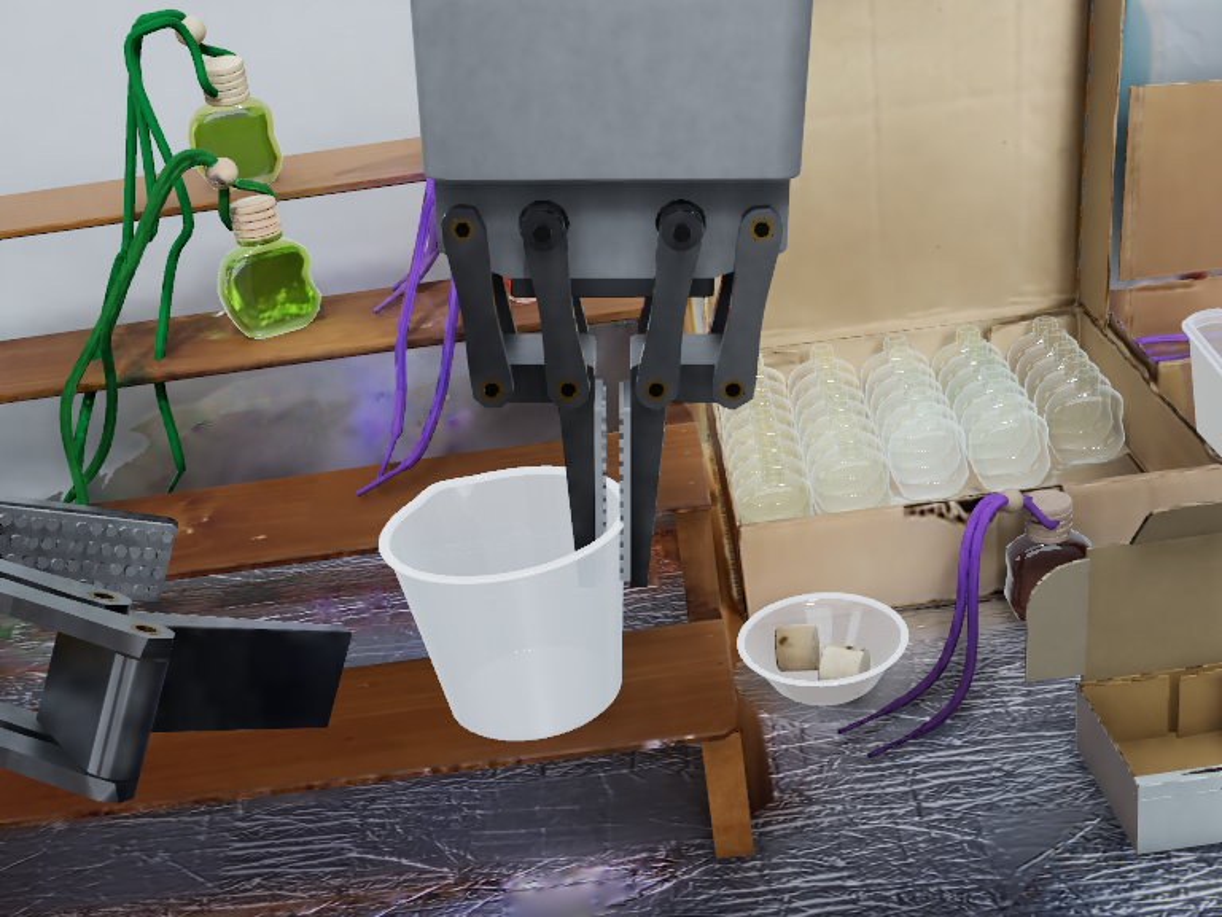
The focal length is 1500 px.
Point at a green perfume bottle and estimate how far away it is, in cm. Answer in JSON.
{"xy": [280, 290], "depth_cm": 62.0}
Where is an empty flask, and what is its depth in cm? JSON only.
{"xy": [912, 448], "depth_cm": 73.4}
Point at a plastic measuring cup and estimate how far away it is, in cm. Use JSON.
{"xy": [492, 578], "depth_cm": 39.7}
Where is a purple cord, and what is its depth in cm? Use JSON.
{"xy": [968, 543], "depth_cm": 60.6}
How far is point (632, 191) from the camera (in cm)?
37.7
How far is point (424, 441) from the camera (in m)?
0.591
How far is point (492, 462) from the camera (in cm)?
60.7
